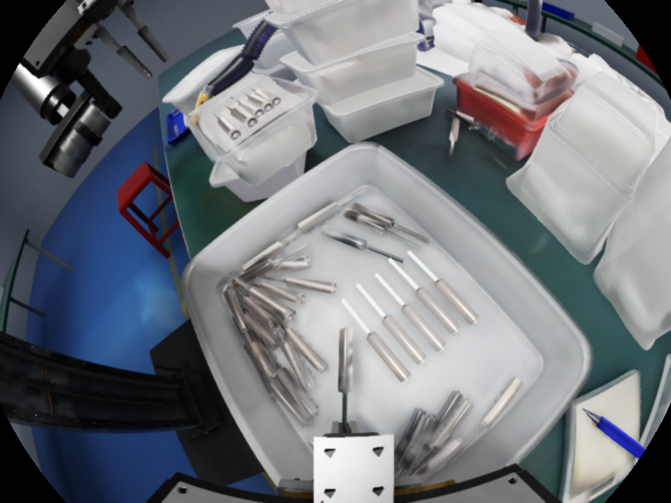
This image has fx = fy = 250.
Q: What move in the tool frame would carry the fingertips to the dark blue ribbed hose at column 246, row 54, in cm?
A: Left: 12.5 cm; up: 40.2 cm; forward: 5.3 cm.
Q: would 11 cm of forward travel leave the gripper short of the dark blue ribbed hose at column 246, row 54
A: No.
